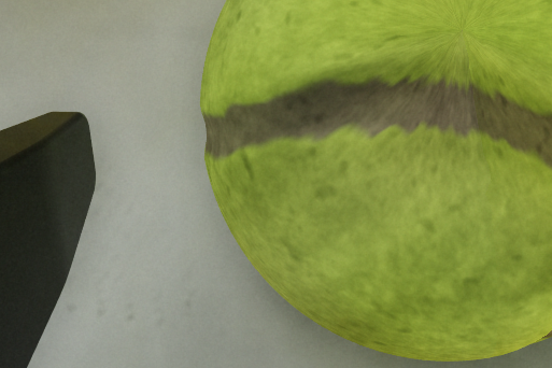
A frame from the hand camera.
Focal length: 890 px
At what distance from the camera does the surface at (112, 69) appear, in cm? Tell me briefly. 15.4 cm or so.
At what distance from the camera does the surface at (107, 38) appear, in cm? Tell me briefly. 15.6 cm or so.
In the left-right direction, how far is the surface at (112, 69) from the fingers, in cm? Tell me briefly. 5.4 cm to the left, approximately.
